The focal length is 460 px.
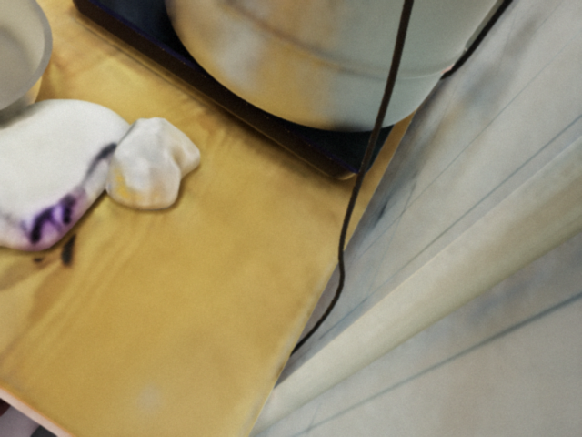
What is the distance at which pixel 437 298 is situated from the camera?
0.180 m

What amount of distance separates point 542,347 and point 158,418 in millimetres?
242

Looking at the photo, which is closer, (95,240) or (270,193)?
(95,240)

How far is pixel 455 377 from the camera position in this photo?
15.3 centimetres

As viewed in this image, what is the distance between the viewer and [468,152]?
0.314 m

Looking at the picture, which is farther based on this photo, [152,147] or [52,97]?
[52,97]

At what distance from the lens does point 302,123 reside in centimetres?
40.7

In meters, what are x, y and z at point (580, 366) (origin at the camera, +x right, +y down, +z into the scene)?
(0.067, 0.034, 0.106)

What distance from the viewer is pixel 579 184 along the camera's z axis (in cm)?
12.7

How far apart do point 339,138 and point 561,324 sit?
330 millimetres

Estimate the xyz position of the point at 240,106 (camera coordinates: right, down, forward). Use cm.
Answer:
(-4.8, -10.7, 43.5)

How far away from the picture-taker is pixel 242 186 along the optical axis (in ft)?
1.361

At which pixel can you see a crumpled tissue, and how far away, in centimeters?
(158, 159), 36.6 centimeters

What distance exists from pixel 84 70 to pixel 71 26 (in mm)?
62

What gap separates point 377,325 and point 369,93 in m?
0.229

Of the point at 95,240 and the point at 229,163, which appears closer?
the point at 95,240

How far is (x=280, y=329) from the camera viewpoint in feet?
1.150

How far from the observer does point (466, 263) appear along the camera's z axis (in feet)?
0.540

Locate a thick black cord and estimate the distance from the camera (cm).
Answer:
[483, 32], 55.3 cm
